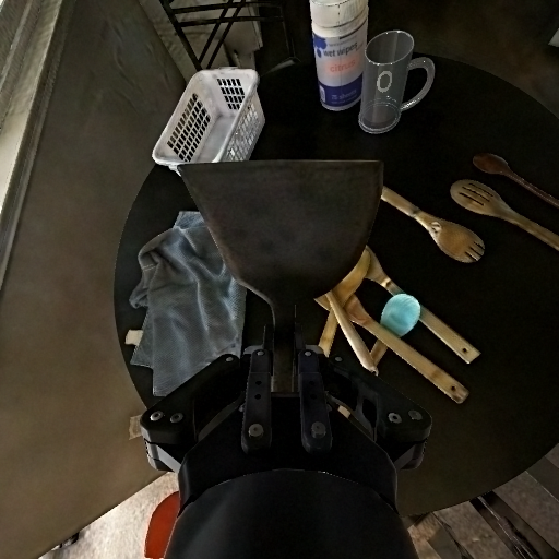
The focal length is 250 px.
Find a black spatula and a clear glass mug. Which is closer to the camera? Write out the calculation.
Black spatula: pixel (251, 218), depth ≈ 12.0 cm
Clear glass mug: pixel (389, 54), depth ≈ 49.8 cm
Compare the depths: 12.0 < 49.8
Answer: black spatula
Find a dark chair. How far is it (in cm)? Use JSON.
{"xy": [171, 19], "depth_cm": 87.6}
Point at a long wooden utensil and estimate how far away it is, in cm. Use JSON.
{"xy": [356, 314], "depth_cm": 46.9}
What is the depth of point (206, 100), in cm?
68.4
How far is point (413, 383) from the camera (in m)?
0.43
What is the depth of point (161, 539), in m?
0.28
